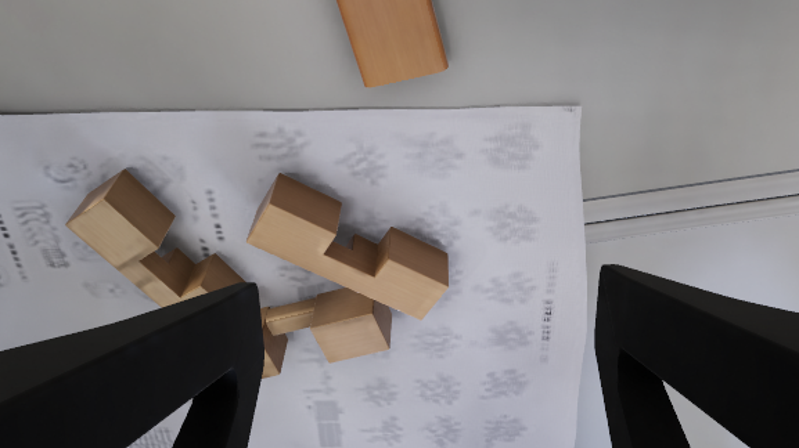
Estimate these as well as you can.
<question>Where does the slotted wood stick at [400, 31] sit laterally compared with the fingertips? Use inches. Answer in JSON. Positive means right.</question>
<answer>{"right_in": -0.4}</answer>
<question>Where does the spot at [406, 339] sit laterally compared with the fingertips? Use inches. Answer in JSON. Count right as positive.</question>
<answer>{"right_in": -0.5}</answer>
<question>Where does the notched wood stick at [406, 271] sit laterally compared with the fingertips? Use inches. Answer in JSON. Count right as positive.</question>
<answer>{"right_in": -0.4}</answer>
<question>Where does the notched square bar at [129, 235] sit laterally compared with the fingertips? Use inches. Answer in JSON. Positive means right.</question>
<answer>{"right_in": -4.1}</answer>
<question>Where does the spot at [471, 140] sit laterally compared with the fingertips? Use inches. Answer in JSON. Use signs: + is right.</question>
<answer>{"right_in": 0.5}</answer>
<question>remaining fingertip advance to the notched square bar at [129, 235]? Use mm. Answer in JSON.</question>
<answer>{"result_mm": 130}</answer>
